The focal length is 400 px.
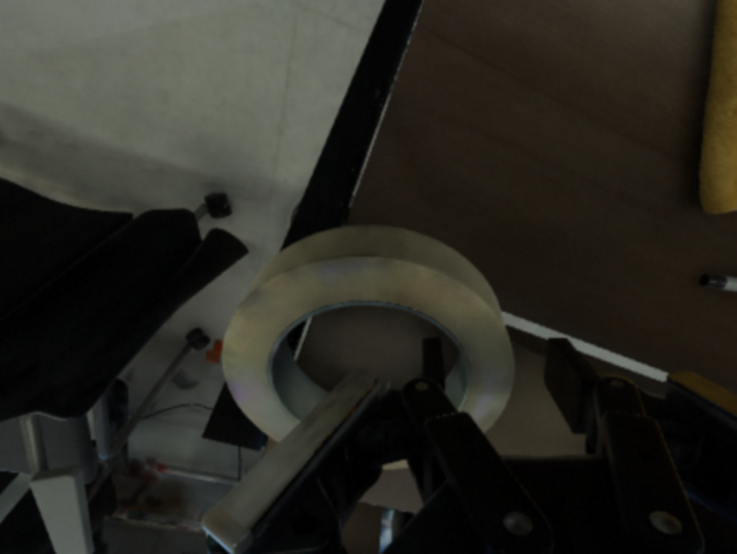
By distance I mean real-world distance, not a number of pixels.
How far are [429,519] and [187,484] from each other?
197.2 centimetres

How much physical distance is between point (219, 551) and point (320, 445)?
27mm

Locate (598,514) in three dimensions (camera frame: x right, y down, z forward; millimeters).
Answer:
(45, 47, 70)

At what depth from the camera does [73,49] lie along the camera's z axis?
94.8 cm

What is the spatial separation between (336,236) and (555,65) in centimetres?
18.1

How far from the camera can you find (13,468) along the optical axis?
0.874 metres

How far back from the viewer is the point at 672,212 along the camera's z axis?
0.261m

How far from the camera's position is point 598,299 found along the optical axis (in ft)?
0.985

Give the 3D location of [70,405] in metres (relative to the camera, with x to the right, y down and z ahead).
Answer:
(-0.398, 0.179, 0.594)

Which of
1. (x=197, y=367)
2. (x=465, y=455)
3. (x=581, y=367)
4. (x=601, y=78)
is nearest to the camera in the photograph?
(x=465, y=455)

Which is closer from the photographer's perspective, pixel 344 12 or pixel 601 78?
pixel 601 78

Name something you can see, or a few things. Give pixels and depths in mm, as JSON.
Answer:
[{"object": "draped chair", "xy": [15, 400], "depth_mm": 563}]

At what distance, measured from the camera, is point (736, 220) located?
0.848 feet

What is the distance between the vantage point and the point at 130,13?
2.959 feet

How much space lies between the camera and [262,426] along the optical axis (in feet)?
0.575

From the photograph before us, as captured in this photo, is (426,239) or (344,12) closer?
(426,239)

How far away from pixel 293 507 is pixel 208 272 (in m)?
0.795

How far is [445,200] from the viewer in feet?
0.905
